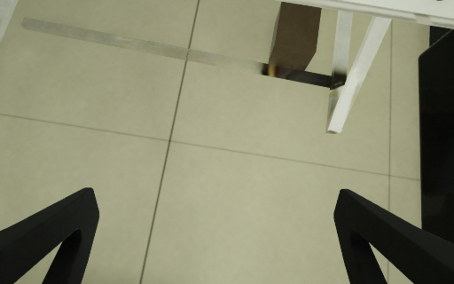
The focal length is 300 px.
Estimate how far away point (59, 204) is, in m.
0.091
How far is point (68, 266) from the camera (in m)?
0.095
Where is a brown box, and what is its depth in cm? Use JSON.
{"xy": [300, 34], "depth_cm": 106.5}
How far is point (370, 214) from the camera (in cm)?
9.0
